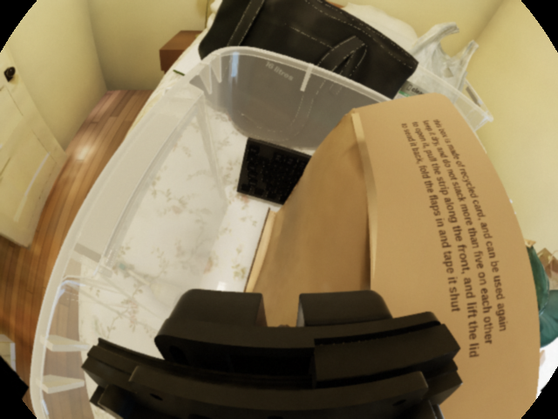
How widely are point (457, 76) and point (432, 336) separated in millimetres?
946

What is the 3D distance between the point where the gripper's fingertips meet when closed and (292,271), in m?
0.083

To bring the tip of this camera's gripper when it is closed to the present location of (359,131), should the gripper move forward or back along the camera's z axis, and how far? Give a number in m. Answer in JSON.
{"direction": "forward", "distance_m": 0.031}

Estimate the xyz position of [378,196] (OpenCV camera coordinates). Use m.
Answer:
(0.067, -0.009, 0.138)

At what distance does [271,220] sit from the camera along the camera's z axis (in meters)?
0.382

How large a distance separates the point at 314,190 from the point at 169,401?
21.1 cm

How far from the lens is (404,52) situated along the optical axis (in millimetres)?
320

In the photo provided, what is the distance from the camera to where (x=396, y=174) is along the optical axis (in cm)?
13.8

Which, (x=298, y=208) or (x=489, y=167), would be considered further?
(x=298, y=208)

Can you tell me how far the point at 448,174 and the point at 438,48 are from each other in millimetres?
869

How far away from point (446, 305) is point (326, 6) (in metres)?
0.498

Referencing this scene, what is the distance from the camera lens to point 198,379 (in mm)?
31

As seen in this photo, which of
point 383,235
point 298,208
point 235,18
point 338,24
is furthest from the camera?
point 235,18

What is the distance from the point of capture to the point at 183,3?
866mm

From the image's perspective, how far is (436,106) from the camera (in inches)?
5.81

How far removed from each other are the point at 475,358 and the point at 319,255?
142 millimetres

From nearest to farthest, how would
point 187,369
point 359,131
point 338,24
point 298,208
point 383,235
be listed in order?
point 187,369
point 383,235
point 359,131
point 298,208
point 338,24

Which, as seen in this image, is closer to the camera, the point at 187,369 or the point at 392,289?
the point at 187,369

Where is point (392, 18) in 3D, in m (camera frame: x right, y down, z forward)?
(0.649, -1.086, 0.800)

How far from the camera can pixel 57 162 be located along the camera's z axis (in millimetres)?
921

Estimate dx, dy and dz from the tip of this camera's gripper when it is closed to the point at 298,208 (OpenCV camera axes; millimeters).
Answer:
(20, -87, 121)

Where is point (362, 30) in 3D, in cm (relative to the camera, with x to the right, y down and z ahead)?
(16.6, -35.7, 31.5)

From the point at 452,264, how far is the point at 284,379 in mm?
112

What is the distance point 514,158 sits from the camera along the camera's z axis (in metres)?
0.732

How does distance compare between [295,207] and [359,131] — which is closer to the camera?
[359,131]

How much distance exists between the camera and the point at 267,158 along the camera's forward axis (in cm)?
33.1

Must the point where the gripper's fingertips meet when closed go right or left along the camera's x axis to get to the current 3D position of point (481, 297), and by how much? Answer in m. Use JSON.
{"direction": "right", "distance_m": 0.103}
